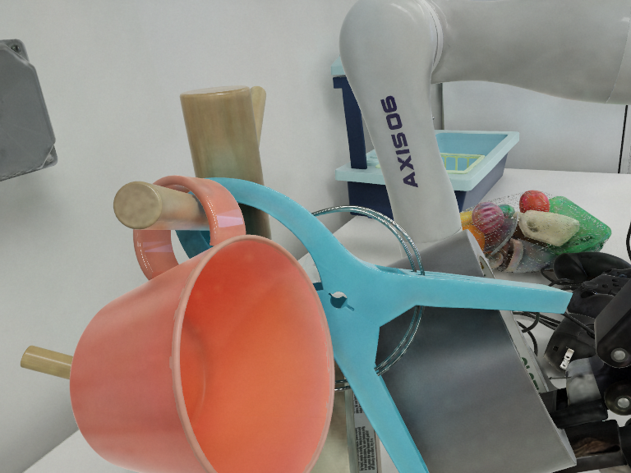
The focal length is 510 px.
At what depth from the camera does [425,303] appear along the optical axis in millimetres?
147

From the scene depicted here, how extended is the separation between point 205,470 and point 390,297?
0.235ft

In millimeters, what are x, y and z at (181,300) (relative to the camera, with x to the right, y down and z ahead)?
(-25, 12, 98)

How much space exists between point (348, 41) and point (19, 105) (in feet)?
0.896

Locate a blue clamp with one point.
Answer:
(371,289)

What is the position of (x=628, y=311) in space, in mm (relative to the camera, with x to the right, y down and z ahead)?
(112, 27, 176)

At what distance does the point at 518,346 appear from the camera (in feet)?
0.792

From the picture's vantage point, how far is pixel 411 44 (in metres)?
0.434

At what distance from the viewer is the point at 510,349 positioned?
16.3 centimetres

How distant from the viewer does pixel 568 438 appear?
0.686 feet

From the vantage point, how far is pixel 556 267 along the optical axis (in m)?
0.700

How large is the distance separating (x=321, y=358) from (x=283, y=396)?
0.015 metres

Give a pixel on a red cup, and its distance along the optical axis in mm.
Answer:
[140, 374], 100 mm

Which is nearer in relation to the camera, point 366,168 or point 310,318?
point 310,318

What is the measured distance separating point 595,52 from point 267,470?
1.363 ft

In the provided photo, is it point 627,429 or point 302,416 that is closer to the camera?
point 302,416

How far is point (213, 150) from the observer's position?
0.165 meters

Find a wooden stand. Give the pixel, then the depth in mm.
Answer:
(226, 135), 164 mm

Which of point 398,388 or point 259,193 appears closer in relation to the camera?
point 259,193

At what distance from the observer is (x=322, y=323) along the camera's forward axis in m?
0.142
